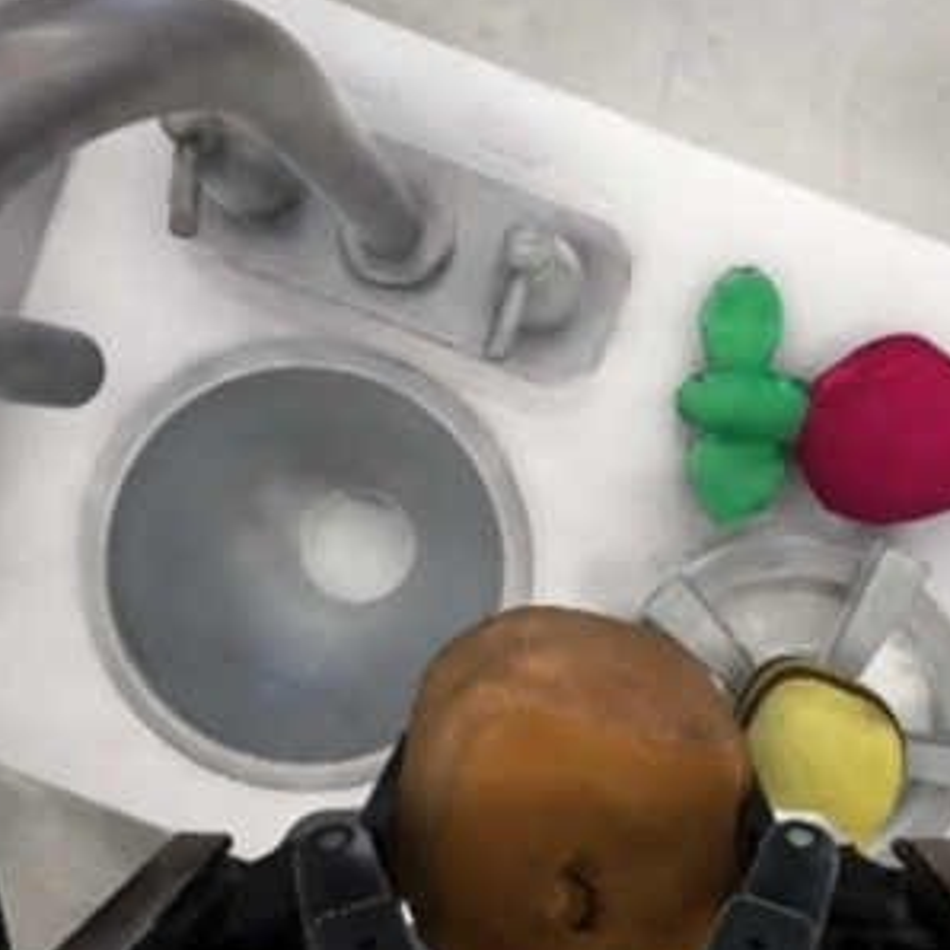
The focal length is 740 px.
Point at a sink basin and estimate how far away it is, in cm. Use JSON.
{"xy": [294, 581], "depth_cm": 33.0}
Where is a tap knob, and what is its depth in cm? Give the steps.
Location: (530, 301)
Edges: (494, 288), (579, 301)
Size in the image = √((579 - 494)² + (301 - 288)²) = 86 px
True size ≈ 2.8 cm
Depth = focal length · true size / size in the image = 740 · 2.8 / 86 = 24.1 cm
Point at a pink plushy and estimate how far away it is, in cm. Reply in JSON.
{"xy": [900, 396], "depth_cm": 22.5}
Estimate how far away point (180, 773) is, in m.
0.275
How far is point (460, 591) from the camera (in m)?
0.314
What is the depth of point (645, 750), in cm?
13.0
